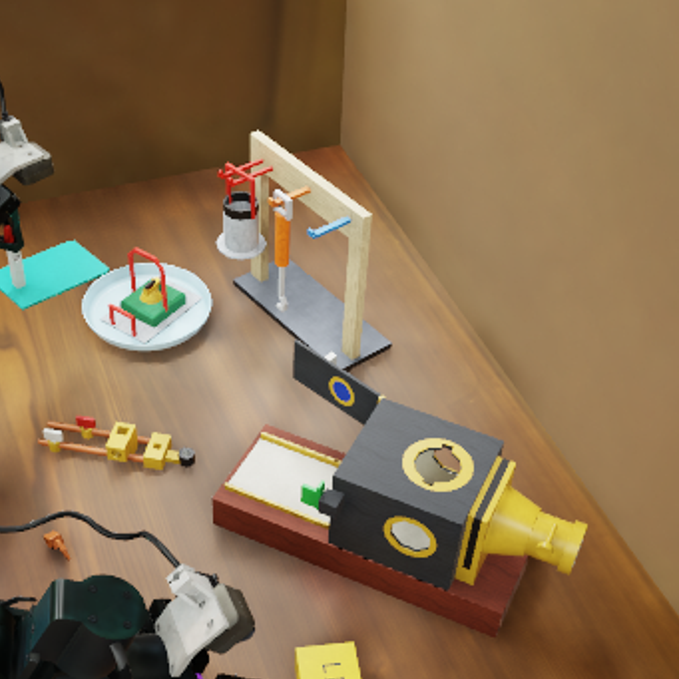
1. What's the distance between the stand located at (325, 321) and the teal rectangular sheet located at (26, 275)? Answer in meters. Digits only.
0.44
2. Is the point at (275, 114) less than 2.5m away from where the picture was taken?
Yep
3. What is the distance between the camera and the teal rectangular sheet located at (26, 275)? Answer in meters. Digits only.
1.38
